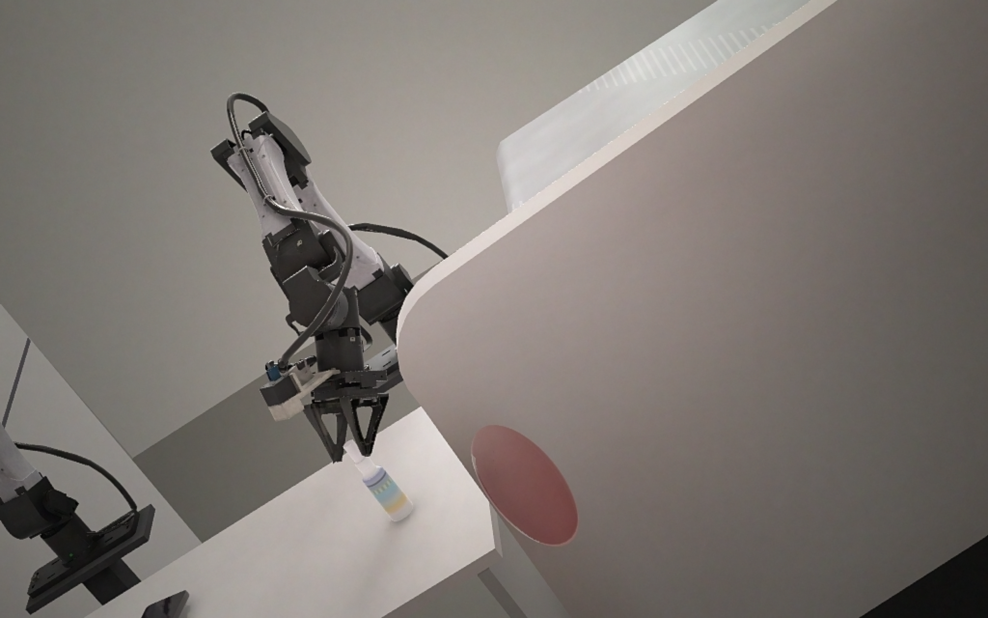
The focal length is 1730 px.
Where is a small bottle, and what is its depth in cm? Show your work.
Location: (390, 495)
Opposite edges: (368, 468), (405, 516)
Apparent size = √((405 - 368)² + (516 - 468)²) = 61 px
True size ≈ 7.8 cm
Distance = focal length · true size / apparent size = 1730 · 7.8 / 61 = 221.2 cm
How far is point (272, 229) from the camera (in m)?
2.149
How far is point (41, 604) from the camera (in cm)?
261.6
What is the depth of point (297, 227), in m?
2.132
